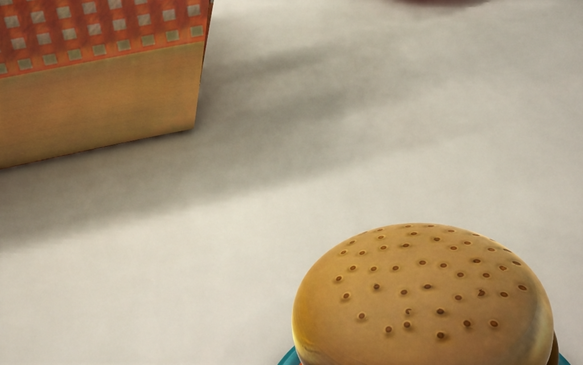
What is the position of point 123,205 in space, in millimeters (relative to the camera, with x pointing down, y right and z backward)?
(10, -72, -394)

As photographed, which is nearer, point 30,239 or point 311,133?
point 30,239

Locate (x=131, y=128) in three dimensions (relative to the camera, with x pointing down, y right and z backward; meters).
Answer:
(-0.026, -0.075, -0.430)

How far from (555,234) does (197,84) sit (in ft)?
0.57

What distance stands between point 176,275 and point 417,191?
0.11 metres

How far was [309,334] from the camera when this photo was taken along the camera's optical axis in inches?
9.10

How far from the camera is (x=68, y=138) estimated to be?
42.5 cm

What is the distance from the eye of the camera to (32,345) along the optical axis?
325 millimetres

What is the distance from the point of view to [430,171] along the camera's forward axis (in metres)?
0.39

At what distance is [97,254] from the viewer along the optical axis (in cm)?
36.6

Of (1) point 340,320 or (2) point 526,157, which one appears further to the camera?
(2) point 526,157

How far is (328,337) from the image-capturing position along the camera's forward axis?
22.6 centimetres

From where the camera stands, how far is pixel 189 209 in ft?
1.27

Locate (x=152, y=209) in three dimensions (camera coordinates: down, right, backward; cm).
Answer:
(1.2, -5.9, -38.9)

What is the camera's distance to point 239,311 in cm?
33.0

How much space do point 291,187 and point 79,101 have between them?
10.4 cm

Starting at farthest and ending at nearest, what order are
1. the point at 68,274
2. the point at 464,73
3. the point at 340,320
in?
the point at 464,73 → the point at 68,274 → the point at 340,320

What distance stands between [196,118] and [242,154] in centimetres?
4.4

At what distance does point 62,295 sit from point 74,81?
0.339ft

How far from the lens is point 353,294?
0.23 meters

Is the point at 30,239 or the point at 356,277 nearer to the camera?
the point at 356,277

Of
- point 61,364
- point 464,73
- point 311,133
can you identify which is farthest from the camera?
point 464,73

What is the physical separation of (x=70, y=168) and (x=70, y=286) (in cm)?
8.8
